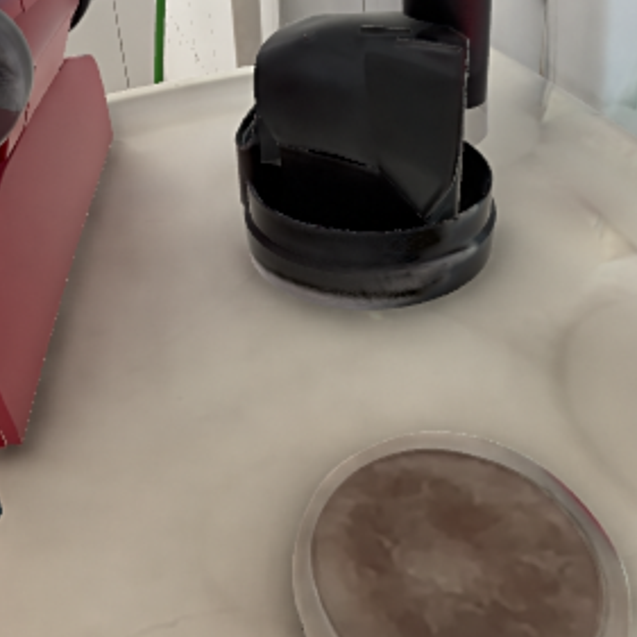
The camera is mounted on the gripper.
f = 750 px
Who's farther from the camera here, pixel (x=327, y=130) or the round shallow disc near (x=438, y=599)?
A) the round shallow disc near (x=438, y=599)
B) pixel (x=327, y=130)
B) pixel (x=327, y=130)
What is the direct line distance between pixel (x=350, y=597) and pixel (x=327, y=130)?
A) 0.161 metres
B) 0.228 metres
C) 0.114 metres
A) 0.161 metres
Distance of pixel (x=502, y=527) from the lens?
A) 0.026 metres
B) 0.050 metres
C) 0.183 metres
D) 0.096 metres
C) 0.183 metres
